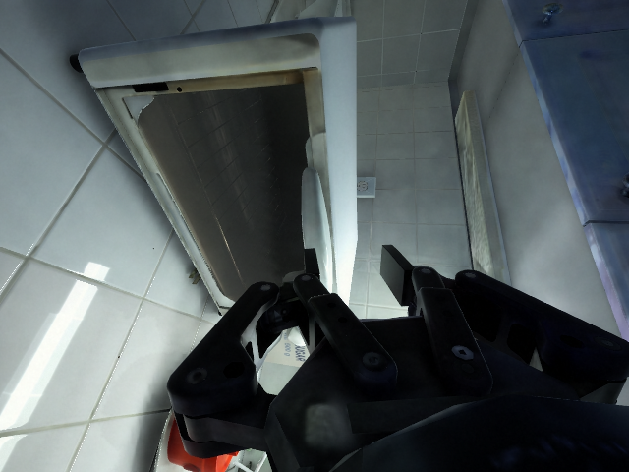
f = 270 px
(1) Report the depth difference of pixel (125, 277) with respect to the toaster oven near (266, 123). Roughly is fine.
Solution: about 3 inches
(2) Give me the depth of pixel (29, 129). Roughly is fine.
Solution: about 7 inches
(3) Guess how far pixel (34, 7) is from the lens. Roughly is fine.
Solution: about 7 inches
(4) Measure how much further back pixel (436, 215) is relative to pixel (95, 68). Roughly is fine.
Solution: about 19 inches
(5) need distance pixel (58, 407) to the toaster oven near (266, 123)
Roughly is fine.
Solution: about 11 inches
(6) Report the point-to-point distance between pixel (34, 7) and pixel (95, 68). Roughly is fine.
Solution: about 2 inches
(7) If you measured straight from pixel (436, 215) to pixel (125, 277) with a ruler, what would you get? Roughly is fine.
Solution: about 26 inches
(8) What's the z-distance of pixel (528, 128) from the camera? Roughly is fine.
Solution: about 18 inches
